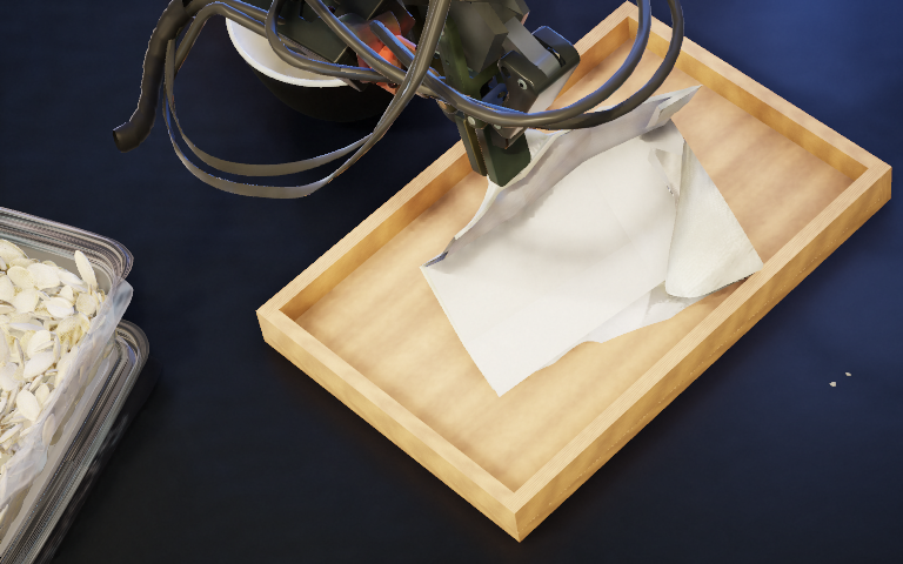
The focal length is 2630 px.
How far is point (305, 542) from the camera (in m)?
1.25
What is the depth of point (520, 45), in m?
1.10
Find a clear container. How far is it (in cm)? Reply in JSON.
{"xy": [66, 401], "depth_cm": 123.1}
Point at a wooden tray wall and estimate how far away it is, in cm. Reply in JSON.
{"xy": [435, 176], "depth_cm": 134.4}
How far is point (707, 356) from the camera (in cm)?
127.6
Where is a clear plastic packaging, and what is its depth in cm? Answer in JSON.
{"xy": [71, 481], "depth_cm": 127.5}
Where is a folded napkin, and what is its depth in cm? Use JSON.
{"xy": [597, 250], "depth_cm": 129.5}
